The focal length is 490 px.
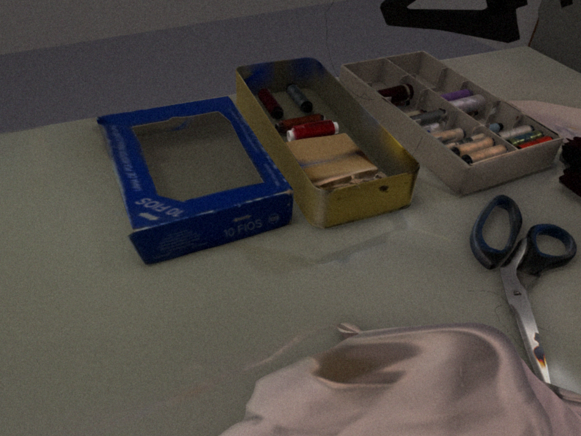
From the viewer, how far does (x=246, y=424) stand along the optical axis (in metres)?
0.25

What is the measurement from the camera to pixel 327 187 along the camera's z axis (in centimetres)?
45.8

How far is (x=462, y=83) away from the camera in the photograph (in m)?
0.61

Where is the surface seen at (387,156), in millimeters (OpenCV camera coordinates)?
(100, -64, 507)

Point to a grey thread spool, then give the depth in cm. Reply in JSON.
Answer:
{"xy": [306, 108], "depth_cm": 60.4}

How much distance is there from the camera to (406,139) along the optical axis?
1.795ft

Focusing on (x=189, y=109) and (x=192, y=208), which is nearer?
(x=192, y=208)

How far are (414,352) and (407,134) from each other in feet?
1.06

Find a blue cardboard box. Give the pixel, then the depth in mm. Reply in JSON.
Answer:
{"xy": [195, 170], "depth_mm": 448}

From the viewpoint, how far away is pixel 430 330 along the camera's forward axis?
286mm

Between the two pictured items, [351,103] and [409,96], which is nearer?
[351,103]

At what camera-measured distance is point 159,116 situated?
1.704ft

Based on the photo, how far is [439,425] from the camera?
24.7 cm

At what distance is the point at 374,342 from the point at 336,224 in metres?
0.17

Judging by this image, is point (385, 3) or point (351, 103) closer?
point (385, 3)

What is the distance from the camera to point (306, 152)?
18.87 inches

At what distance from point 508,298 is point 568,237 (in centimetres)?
10.4

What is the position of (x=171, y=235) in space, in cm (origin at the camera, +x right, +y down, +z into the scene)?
(-9.7, 1.4, 40.1)

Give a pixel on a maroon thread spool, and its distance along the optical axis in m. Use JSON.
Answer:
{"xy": [274, 107], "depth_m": 0.580}

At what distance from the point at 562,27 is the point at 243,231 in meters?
0.69
